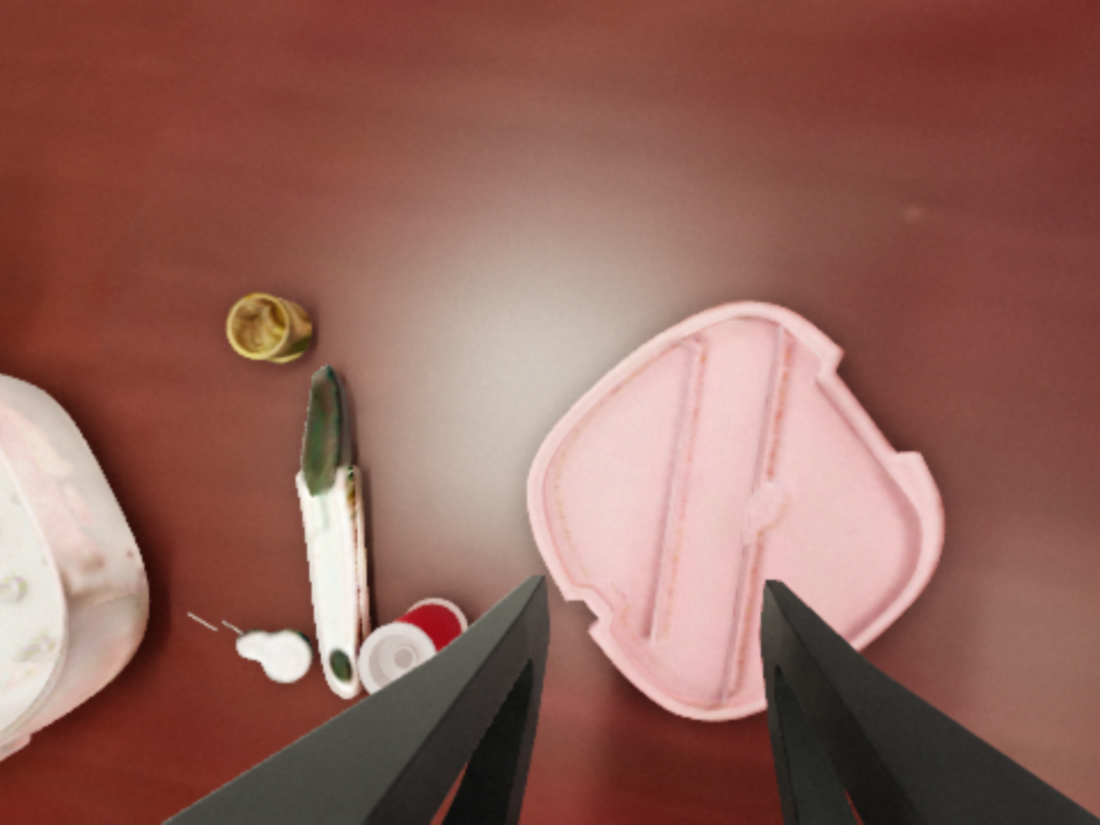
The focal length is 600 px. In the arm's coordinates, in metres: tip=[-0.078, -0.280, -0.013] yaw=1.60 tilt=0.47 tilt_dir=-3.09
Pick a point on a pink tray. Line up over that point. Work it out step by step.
Pink tray: at (651, 482)
Going straight down, the gripper lands at: (660, 535)
Offset right in the image ≈ -0.003 m
Offset up in the image ≈ 0.017 m
Image right, in the arm's axes = (cos(yaw), sin(yaw)) = (cos(1.60), sin(1.60)) = (-0.029, 1.000)
Image up, in the arm's axes = (-sin(yaw), cos(yaw)) = (-1.000, -0.029)
Move = offset right * image right + offset up * image up = -0.003 * (-0.029, 1.000) + 0.017 * (-1.000, -0.029) = (-0.017, -0.003) m
New position = tip + move = (-0.078, -0.280) + (-0.017, -0.003) = (-0.095, -0.283) m
Distance to move = sqrt((-0.017)^2 + (-0.003)^2) = 0.017 m
Lined up already (within 0.02 m)? 0.017 < 0.02, so yes
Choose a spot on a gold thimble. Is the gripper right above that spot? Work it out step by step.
Gold thimble: at (266, 338)
Going straight down, the gripper lands at: (660, 535)
Offset right in the image ≈ -0.133 m
Offset up in the image ≈ 0.064 m
Image right, in the arm's axes = (cos(yaw), sin(yaw)) = (cos(1.60), sin(1.60)) = (-0.029, 1.000)
Image up, in the arm's axes = (-sin(yaw), cos(yaw)) = (-1.000, -0.029)
Move = offset right * image right + offset up * image up = -0.133 * (-0.029, 1.000) + 0.064 * (-1.000, -0.029) = (-0.060, -0.135) m
New position = tip + move = (-0.078, -0.280) + (-0.060, -0.135) = (-0.138, -0.415) m
Distance to move = sqrt((-0.060)^2 + (-0.135)^2) = 0.148 m
Lined up (within 0.02 m)? 0.148 >= 0.02, so no
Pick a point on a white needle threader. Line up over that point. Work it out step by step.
White needle threader: at (285, 647)
Going straight down, the gripper lands at: (660, 535)
Offset right in the image ≈ -0.123 m
Offset up in the image ≈ -0.038 m
Image right, in the arm's axes = (cos(yaw), sin(yaw)) = (cos(1.60), sin(1.60)) = (-0.029, 1.000)
Image up, in the arm's axes = (-sin(yaw), cos(yaw)) = (-1.000, -0.029)
Move = offset right * image right + offset up * image up = -0.123 * (-0.029, 1.000) + (-0.038) * (-1.000, -0.029) = (0.042, -0.122) m
New position = tip + move = (-0.078, -0.280) + (0.042, -0.122) = (-0.036, -0.402) m
Distance to move = sqrt(0.042^2 + (-0.122)^2) = 0.129 m
Lined up already (within 0.02 m)? 0.129 >= 0.02, so no
